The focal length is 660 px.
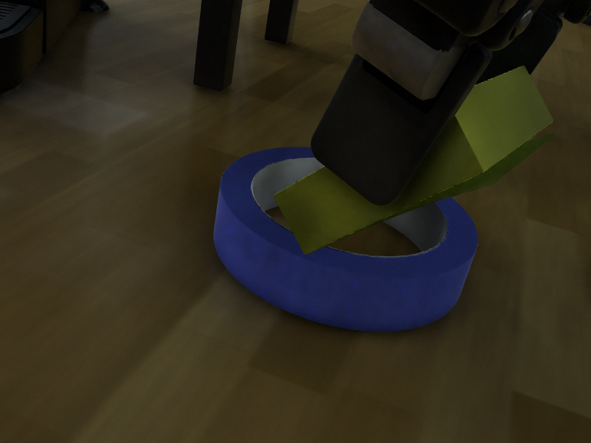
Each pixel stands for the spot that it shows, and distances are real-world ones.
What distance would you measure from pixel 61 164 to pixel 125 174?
28 millimetres

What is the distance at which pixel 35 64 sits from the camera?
384 mm

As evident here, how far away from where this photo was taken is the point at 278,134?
1.199 feet

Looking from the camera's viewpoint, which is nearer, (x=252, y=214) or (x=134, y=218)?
(x=252, y=214)

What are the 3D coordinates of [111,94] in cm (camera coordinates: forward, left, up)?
(37.4, 10.4, 7.2)

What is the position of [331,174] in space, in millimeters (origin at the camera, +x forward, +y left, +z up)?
(143, -8, 10)

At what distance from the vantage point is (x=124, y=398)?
17.7cm

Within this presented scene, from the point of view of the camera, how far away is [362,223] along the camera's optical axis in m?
0.14

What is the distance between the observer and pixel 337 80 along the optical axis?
1.579ft

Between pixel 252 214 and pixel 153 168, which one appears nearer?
pixel 252 214

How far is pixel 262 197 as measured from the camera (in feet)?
0.90

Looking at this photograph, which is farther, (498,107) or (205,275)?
(205,275)

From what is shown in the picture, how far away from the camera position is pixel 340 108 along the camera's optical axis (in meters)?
0.13

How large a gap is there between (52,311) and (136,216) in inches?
2.60

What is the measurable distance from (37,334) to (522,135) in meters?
0.14

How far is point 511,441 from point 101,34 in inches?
15.92

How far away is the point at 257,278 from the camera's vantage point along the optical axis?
0.22m
